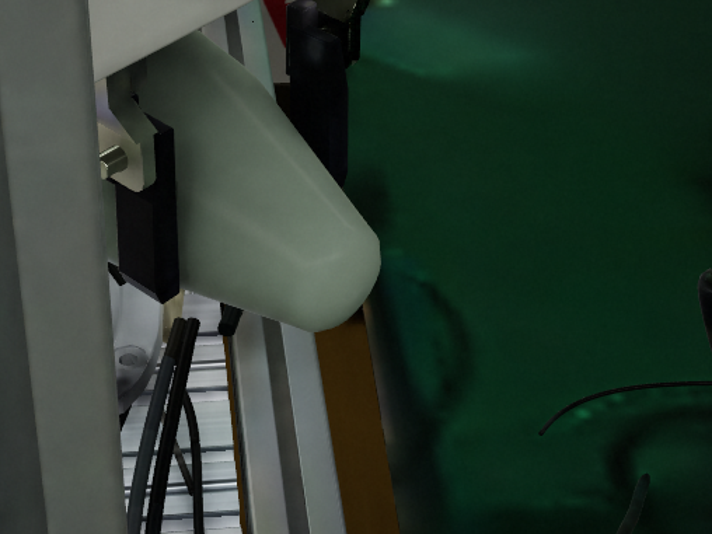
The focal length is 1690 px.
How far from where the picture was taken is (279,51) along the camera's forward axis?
1888mm

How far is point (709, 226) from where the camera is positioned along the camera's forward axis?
96.0 cm

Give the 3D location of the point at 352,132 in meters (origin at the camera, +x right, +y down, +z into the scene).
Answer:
(-0.002, -0.082, 1.029)

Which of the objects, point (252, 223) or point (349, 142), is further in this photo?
point (349, 142)

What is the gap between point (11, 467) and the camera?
24.7 cm

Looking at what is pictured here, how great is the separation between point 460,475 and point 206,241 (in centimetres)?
35.1

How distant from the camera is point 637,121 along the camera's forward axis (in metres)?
1.047

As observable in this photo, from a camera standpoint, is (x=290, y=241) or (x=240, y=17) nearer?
(x=290, y=241)

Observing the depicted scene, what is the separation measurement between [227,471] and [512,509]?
5.37 inches

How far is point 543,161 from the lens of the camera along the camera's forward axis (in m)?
1.008

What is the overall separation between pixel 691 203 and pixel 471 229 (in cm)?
13.2

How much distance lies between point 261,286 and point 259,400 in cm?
30.9

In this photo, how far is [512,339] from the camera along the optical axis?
2.874 feet

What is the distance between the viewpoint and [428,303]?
2.947 feet

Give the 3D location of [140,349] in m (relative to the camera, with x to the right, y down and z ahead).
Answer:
(-0.097, 0.037, 0.764)

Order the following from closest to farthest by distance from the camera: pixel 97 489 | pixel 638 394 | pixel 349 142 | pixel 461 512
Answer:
pixel 97 489, pixel 461 512, pixel 638 394, pixel 349 142

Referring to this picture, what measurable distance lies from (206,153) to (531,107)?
60.6cm

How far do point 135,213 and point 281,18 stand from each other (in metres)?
1.505

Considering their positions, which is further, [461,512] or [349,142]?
[349,142]

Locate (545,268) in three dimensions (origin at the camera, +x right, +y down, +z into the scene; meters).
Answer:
(0.104, 0.001, 0.925)

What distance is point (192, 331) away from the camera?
0.751m

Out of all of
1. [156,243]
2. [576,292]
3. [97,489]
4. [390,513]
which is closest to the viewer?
[97,489]

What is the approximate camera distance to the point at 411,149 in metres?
1.016
